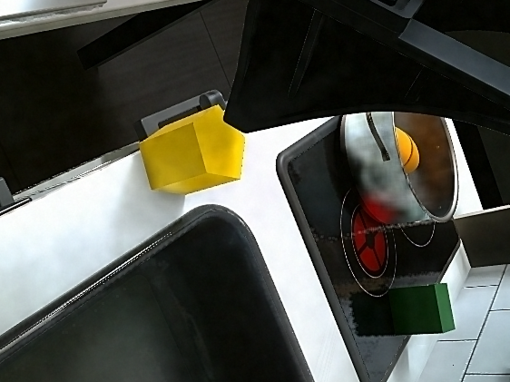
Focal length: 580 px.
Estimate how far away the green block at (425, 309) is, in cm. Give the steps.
Real size ≈ 4.6 cm
Edge pixels: (392, 314), (450, 306)
Apparent size = √((450 − 392)² + (314 − 306)²) = 59 px
Distance from the camera = focal length × real size / apparent size = 580 × 4.6 / 59 = 45.2 cm
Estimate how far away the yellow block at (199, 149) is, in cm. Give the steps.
Real size ≈ 5.5 cm
Edge pixels: (144, 165), (244, 137)
Apparent size = √((244 − 144)² + (165 − 137)²) = 104 px
Distance from the camera = focal length × real size / apparent size = 580 × 5.5 / 104 = 30.7 cm
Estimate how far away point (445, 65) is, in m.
0.172
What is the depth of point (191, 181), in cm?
29.1
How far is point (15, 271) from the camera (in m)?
0.237
